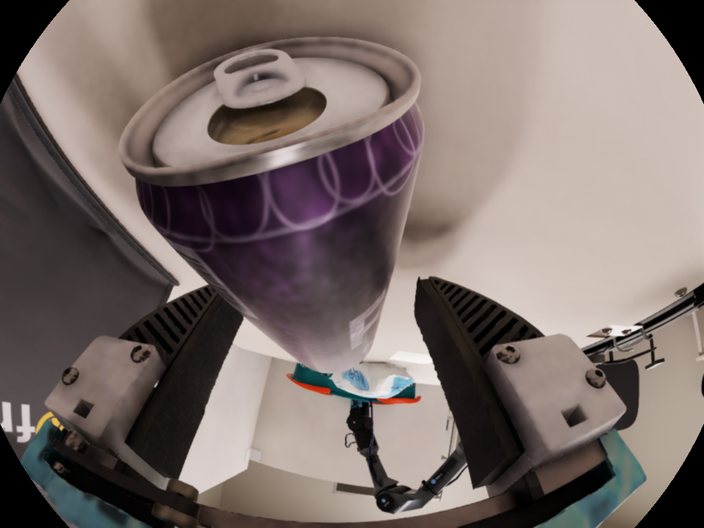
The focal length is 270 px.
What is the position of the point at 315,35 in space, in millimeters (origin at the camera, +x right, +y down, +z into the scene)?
(-9, -57, 49)

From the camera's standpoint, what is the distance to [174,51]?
0.050 metres

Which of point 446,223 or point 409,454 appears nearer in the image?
point 446,223

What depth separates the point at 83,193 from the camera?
4.51 inches

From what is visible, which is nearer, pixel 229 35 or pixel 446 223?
pixel 229 35

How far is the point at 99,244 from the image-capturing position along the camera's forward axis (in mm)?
146

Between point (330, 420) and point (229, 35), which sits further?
point (330, 420)

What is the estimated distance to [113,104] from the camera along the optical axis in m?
0.064

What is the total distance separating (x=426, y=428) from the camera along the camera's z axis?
2.729ft

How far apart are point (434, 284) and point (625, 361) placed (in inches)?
15.93

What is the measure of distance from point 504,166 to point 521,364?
0.060 m

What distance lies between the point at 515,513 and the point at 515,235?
0.332ft

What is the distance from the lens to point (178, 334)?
0.258ft

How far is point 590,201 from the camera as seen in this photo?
0.232 feet

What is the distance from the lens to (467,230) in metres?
0.104

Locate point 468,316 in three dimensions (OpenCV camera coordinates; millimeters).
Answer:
(44, 20, 93)

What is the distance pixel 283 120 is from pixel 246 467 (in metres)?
1.115
